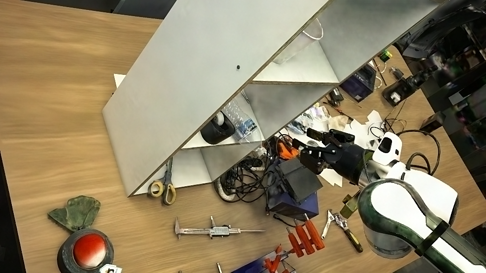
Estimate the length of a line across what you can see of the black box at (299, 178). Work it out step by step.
Real size ≈ 14.5 cm
Endpoints: (288, 159), (309, 194)
Size in the image = √((309 - 288)² + (194 - 159)²) = 41 px
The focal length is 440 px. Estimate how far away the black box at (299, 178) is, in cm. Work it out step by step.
Depth = focal length · real size / size in the image = 440 · 14.5 / 41 = 155.6 cm
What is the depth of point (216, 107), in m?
0.940
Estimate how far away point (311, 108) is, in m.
2.016
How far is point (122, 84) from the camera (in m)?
1.258
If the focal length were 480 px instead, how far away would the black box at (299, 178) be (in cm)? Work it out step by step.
Depth = focal length · real size / size in the image = 480 · 14.5 / 41 = 169.8 cm
